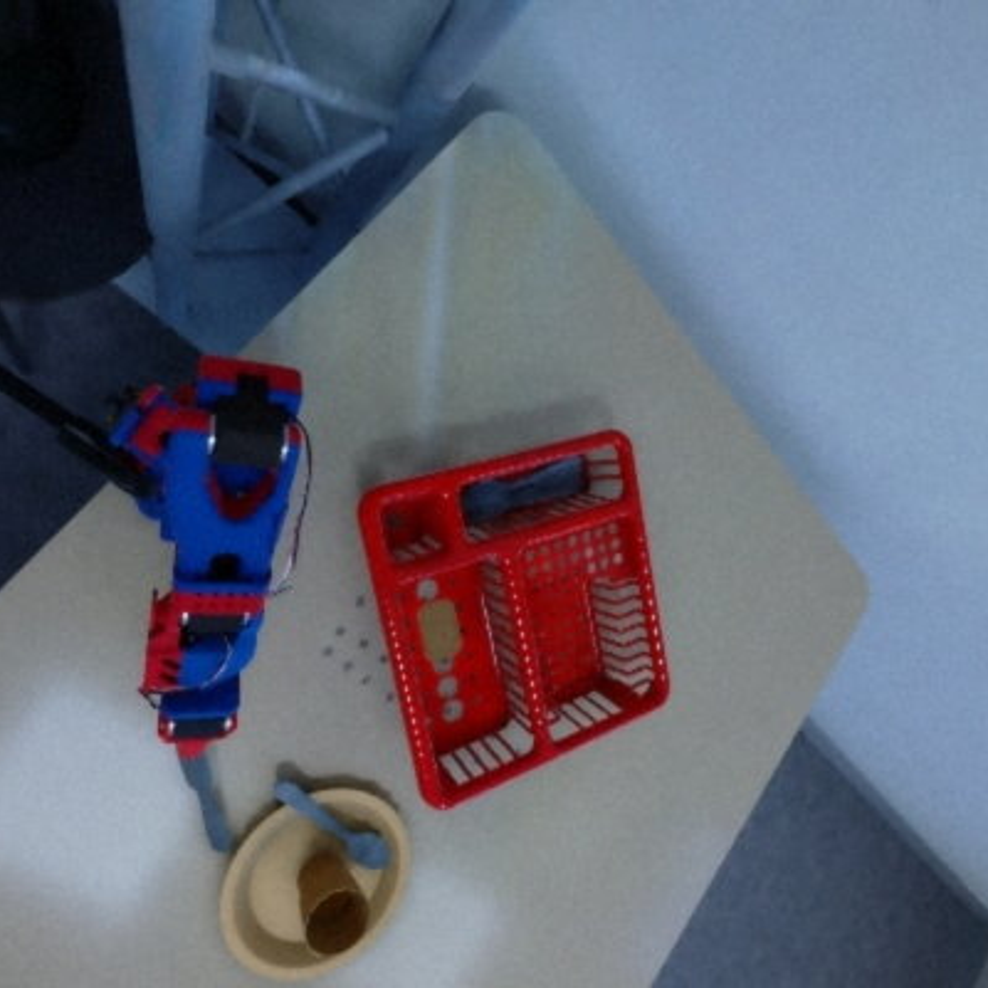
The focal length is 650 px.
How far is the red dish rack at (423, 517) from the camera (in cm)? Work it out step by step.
Real size ≈ 28.8 cm
Edges: (488, 457), (557, 757)
Size in pixels = √((557 − 488)² + (757 − 457)²) = 308 px
Distance from the camera = focal length × real size / size in pixels = 650 × 28.8 / 308 = 60.8 cm
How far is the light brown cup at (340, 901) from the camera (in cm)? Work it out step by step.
Real size ≈ 5.7 cm
Edges: (299, 908), (367, 898)
Size in pixels = √((367 − 299)² + (908 − 898)²) = 69 px
Distance from the camera = focal length × real size / size in pixels = 650 × 5.7 / 69 = 53.7 cm
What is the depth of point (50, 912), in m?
0.500
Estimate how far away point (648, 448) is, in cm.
72.9
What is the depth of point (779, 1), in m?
0.491
